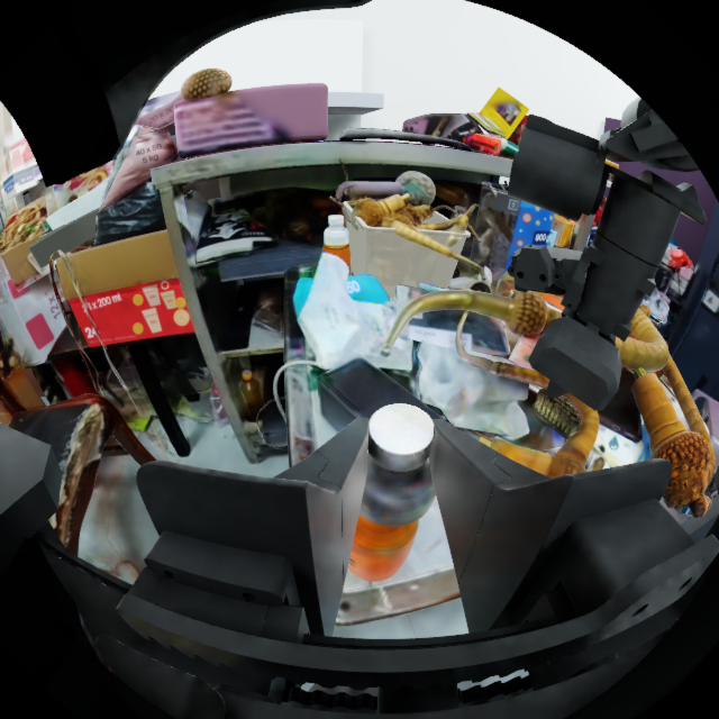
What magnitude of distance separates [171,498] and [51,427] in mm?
848

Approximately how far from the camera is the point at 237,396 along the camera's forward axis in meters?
0.874

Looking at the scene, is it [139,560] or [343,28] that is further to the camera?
[343,28]

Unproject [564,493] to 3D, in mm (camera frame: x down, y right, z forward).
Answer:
(19, 30, 36)

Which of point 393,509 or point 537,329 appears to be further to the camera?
point 537,329

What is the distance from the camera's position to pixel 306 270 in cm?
51.2

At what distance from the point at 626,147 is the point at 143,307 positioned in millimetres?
898

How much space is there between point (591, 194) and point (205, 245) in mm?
649

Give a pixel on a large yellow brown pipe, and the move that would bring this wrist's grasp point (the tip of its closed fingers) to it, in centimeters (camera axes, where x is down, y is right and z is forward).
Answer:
(527,320), offset (-6.8, 16.8, 19.3)

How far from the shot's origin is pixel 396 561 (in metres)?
0.149

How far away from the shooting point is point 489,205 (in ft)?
1.533

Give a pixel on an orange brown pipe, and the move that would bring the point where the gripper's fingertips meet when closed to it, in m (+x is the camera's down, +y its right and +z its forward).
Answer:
(694, 471), offset (0.076, 0.296, 0.045)

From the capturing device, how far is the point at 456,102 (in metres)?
1.034

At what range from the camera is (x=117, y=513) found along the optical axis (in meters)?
0.751

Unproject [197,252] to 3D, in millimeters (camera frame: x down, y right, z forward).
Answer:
(-221, -334, 562)

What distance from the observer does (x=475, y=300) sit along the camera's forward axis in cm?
32.6

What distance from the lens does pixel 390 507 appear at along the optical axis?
10.2cm

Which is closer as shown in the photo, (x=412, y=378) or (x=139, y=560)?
(x=412, y=378)

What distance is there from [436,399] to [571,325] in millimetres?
137
